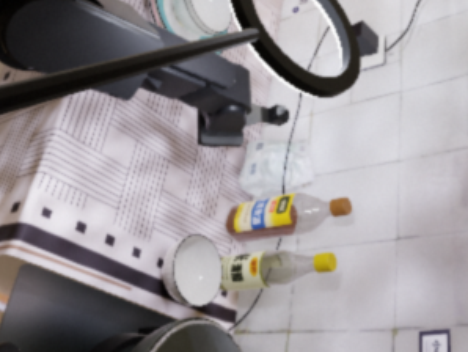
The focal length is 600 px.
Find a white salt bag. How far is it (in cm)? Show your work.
Pixel: (272, 157)
Edge pixels: (240, 172), (309, 155)
Span in pixels = √((309 − 240)² + (172 − 155)²) = 71 px
Actual span ≈ 14.4 cm
Distance from the camera = focal length × actual span ÷ span in pixels = 600 × 14.4 ÷ 71 = 121.7 cm
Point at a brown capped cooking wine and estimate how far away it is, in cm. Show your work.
Pixel: (269, 220)
Edge pixels: (284, 194), (291, 235)
Span in pixels = √((291 − 284)² + (235 − 194)²) = 42 px
Actual span ≈ 7.4 cm
Distance from the camera = focal length × actual span ÷ span in pixels = 600 × 7.4 ÷ 42 = 105.7 cm
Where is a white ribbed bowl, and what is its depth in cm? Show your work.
Pixel: (186, 272)
Edge pixels: (192, 234), (192, 306)
Span in pixels = 306 − 234 = 72 px
Actual span ≈ 11.7 cm
Distance from the camera = focal length × actual span ÷ span in pixels = 600 × 11.7 ÷ 72 = 97.5 cm
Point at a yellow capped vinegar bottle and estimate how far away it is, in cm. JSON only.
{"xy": [234, 269], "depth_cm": 105.9}
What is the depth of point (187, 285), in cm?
102.4
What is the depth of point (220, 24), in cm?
114.5
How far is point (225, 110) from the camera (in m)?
0.833
